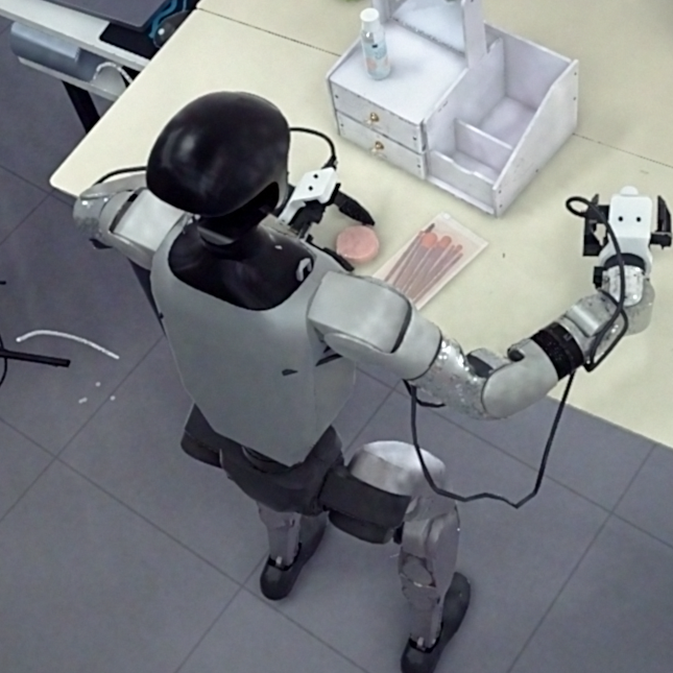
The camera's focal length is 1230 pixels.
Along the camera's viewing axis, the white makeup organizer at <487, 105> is 1.7m out.
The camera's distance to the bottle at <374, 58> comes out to 1.6m.
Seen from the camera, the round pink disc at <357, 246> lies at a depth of 1.6m.
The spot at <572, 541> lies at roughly 2.2m from the camera.
